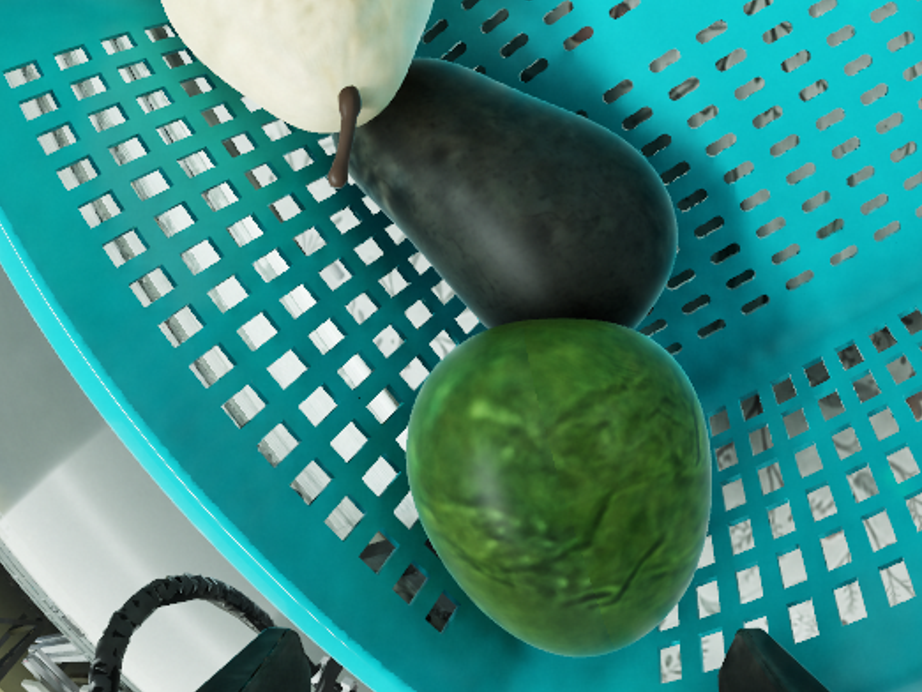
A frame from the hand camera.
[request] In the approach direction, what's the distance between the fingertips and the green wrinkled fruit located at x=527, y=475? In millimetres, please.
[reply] around 14 mm
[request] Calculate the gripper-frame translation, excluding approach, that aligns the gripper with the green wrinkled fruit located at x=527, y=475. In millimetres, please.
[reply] right by 2 mm / up by 32 mm
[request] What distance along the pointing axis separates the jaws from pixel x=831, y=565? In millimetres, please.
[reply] around 90 mm
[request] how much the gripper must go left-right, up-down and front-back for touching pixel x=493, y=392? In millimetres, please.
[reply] left by 3 mm / up by 42 mm / forward by 24 mm
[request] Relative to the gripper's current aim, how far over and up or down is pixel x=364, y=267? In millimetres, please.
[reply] left by 39 mm / up by 47 mm
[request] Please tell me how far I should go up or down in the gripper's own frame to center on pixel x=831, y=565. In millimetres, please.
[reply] down by 71 mm
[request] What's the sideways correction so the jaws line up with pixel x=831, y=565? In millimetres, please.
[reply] right by 123 mm
